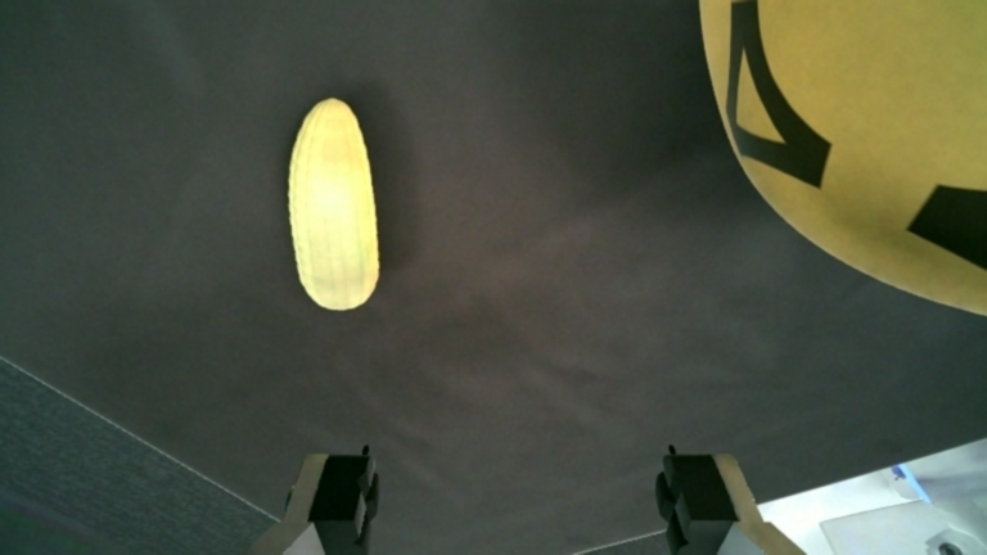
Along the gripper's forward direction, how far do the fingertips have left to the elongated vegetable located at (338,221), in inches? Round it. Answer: 4
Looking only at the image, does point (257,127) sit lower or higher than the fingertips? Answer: Higher.
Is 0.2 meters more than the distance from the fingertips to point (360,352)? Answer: Yep.
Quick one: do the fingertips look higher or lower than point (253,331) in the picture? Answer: Lower.
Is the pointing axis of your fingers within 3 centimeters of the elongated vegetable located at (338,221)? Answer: Nope.
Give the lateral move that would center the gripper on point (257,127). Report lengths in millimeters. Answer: left by 98
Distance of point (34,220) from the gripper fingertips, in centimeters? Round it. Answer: 24
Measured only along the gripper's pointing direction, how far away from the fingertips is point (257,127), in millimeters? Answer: 122
